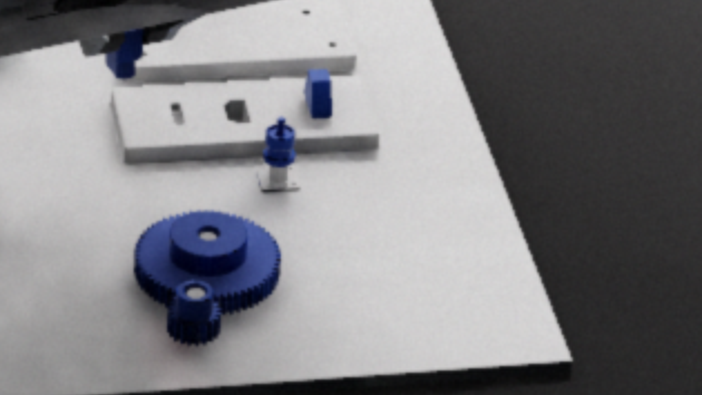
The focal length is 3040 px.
- Camera distance of the small blue block near 324,85? Report lengths in metres. No need to be exact. Just the number.
= 1.4
- What is the distance between the camera and the small blue gear near 199,329? Report lengths in metres. No need to be exact. Just the number.
= 1.3
- The large blue round gear near 159,257 is how far from the camera? Report lengths in metres. No need to be exact. Just the number.
= 1.3
- How far is point 605,50 beyond point 99,32 as seen from the camera? Report lengths in metres. No need to be exact. Just the number.
= 0.2
- Point 290,155 — depth? Report lengths in metres. No need to be exact. Just the number.
= 1.3
